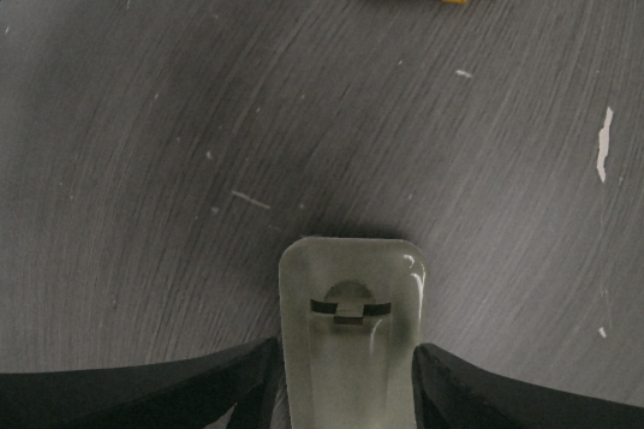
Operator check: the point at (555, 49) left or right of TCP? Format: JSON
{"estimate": "right"}
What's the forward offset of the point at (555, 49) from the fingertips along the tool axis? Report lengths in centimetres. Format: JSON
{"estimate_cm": 3.6}
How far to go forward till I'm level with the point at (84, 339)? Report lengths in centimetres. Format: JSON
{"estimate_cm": 3.0}
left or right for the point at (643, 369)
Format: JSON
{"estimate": "right"}
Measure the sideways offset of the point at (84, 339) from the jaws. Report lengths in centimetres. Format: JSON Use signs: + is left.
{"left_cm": 16.1}
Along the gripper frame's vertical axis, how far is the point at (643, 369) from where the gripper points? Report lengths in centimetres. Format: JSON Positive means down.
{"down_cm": 5.7}
